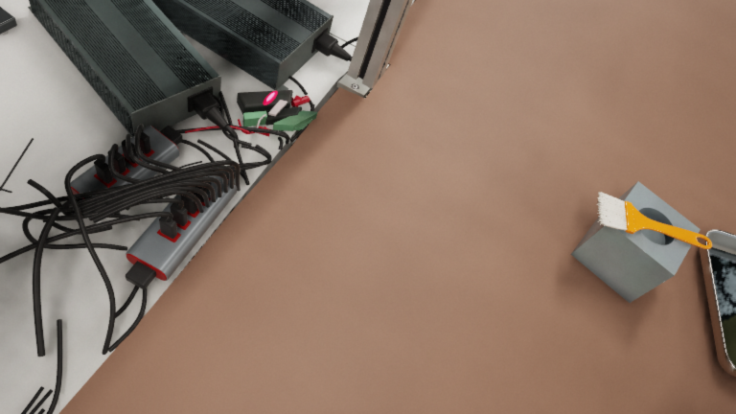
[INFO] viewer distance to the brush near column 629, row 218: 64.2 cm
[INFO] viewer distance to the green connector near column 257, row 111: 69.5 cm
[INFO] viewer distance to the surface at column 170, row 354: 52.8 cm
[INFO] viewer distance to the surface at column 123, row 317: 53.7 cm
